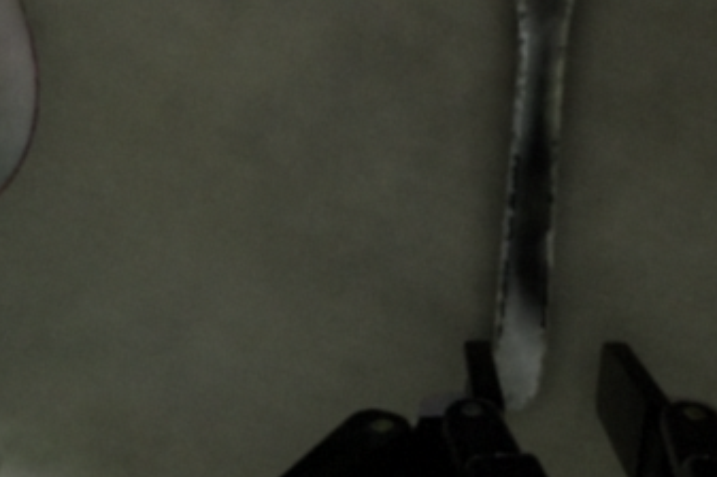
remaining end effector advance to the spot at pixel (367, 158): 0.6 centimetres
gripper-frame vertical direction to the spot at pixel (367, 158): up
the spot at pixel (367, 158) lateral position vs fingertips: left 4.8 centimetres
